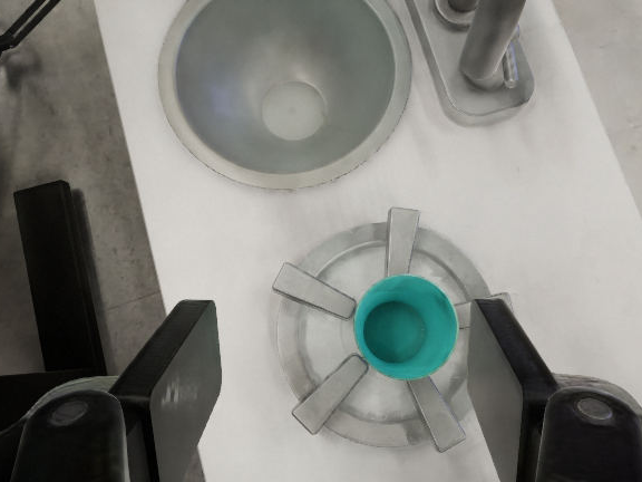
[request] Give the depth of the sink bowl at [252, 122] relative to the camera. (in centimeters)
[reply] Around 42.9 cm.
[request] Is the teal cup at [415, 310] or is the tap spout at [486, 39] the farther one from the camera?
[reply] The teal cup.
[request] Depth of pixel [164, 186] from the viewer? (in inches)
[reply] Around 14.2 in.
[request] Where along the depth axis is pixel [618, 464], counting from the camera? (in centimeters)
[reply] Around 6.1 cm.
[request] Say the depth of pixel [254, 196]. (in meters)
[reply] Around 0.357 m.
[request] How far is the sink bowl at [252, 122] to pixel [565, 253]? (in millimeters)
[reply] Around 244 mm.
